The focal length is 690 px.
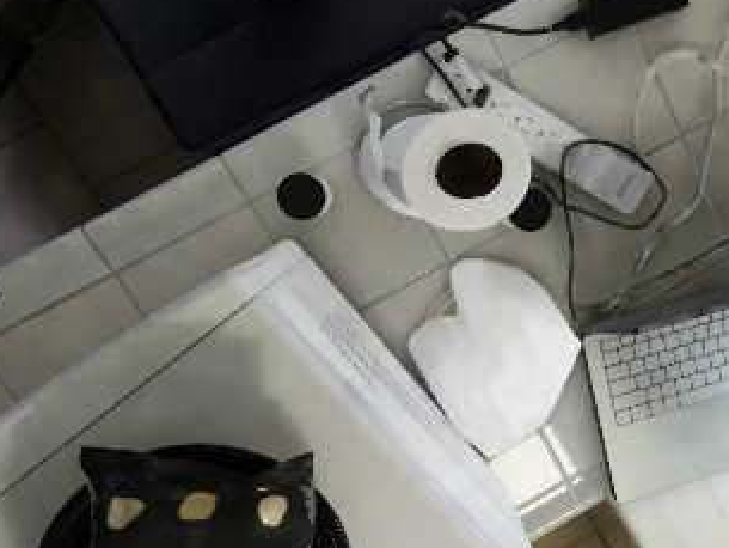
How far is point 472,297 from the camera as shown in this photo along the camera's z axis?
28.68 inches

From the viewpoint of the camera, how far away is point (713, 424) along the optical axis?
2.479 feet

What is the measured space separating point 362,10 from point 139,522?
828 millimetres

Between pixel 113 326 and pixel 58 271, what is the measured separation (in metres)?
0.073

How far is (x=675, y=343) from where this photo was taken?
745 mm

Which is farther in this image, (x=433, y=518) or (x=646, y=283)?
(x=646, y=283)

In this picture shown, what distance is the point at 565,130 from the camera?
0.721 meters

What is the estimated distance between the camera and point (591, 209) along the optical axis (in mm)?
753

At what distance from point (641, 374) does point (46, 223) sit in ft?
4.634

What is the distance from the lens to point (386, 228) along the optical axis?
0.766m

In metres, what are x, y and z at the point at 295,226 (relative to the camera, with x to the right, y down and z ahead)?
(-0.067, -0.049, 0.769)

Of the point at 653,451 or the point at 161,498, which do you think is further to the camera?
the point at 653,451

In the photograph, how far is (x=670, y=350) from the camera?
2.449ft

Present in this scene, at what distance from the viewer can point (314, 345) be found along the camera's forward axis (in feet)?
1.636

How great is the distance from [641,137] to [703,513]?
0.479 m

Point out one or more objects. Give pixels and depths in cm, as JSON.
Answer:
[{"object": "paper towel roll", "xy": [405, 154], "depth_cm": 47.1}, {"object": "laptop", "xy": [701, 374], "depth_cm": 74.8}, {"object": "white cloth", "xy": [517, 352], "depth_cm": 71.2}, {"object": "black power adapter", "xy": [603, 20], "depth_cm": 70.0}]

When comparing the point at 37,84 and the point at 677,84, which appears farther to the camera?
the point at 37,84

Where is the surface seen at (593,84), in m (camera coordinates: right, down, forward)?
(0.254, -0.210, 0.738)
